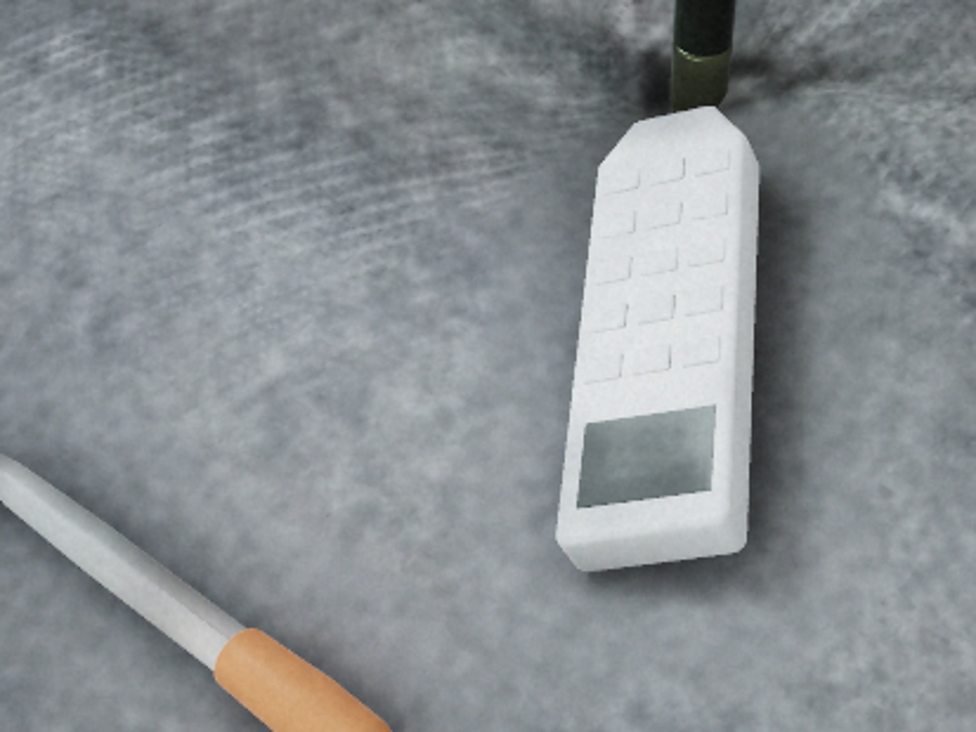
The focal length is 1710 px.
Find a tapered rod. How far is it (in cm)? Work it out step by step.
Pixel: (209, 626)
Endpoints: (94, 578), (125, 538)
Apparent size = sqrt((125 - 94)^2 + (578 - 538)^2) = 51 px
Real size ≈ 1.2 cm
Distance from the camera = focal length * real size / apparent size = 1710 * 1.2 / 51 = 40.2 cm
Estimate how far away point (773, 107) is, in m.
0.507
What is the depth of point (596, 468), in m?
0.408
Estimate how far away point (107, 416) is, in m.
0.455
